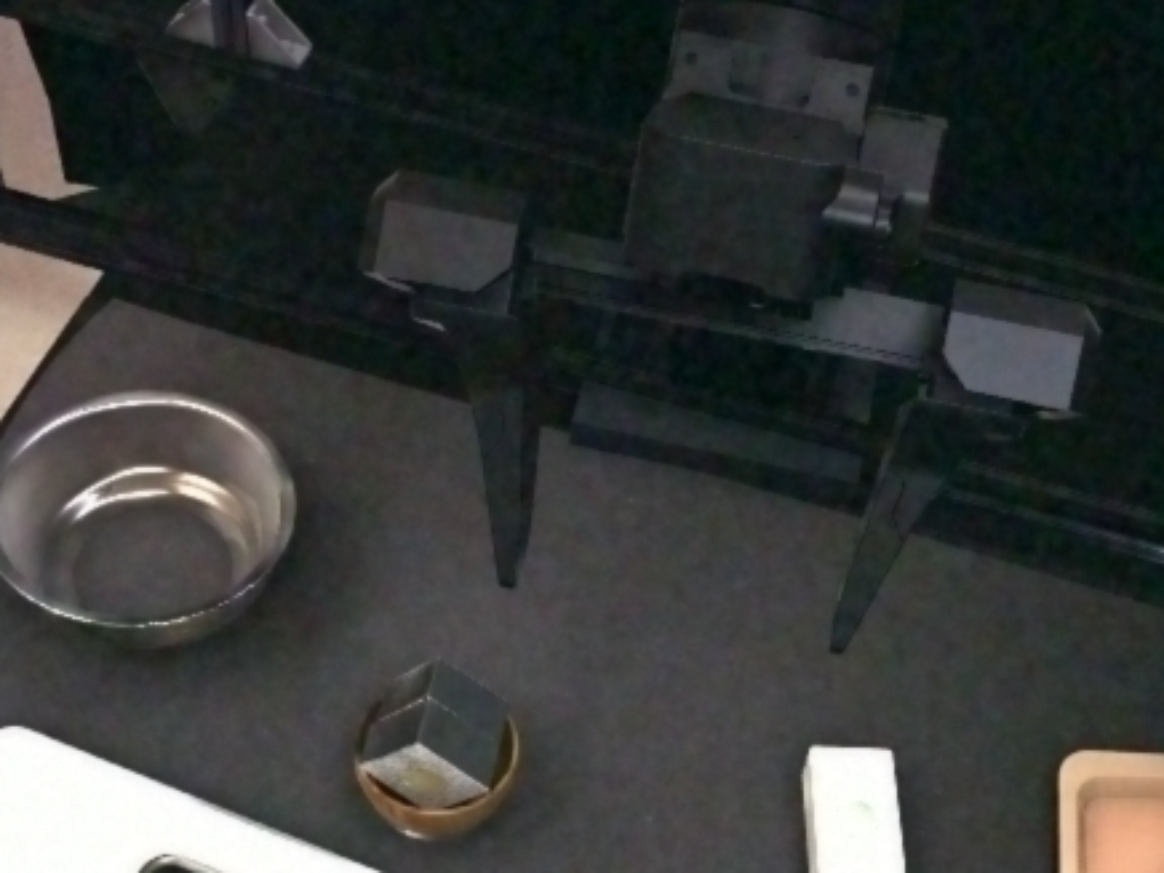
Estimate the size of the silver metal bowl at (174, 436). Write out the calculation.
Actual span ≈ 12.6 cm
Opposite edges: (23, 435), (259, 592)
Span in pixels = √((259 - 23)² + (592 - 435)²) = 283 px
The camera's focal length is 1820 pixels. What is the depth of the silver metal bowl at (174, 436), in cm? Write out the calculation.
Distance = focal length × actual span / span in pixels = 1820 × 12.6 / 283 = 81.0 cm
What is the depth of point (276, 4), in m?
1.004
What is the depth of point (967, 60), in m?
0.949
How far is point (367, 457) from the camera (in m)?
0.859
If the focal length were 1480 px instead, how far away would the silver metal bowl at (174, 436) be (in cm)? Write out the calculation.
Distance = focal length × actual span / span in pixels = 1480 × 12.6 / 283 = 65.9 cm
